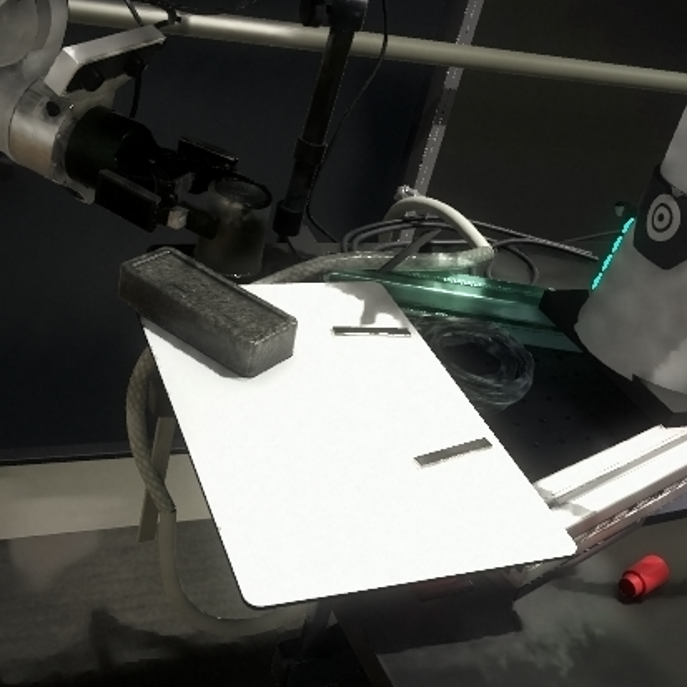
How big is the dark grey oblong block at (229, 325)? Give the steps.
Actual span: about 13.4 cm
Edge pixels: (121, 263), (288, 359)
Span in the image = sqrt((288 - 121)^2 + (359 - 263)^2) = 193 px
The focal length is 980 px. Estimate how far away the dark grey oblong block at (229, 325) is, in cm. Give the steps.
Distance = focal length * actual span / span in the image = 980 * 13.4 / 193 = 68.0 cm
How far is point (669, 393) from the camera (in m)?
0.725
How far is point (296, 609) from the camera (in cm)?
87.2
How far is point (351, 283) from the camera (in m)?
0.772
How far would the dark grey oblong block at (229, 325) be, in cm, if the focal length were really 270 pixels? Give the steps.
Distance = focal length * actual span / span in the image = 270 * 13.4 / 193 = 18.7 cm
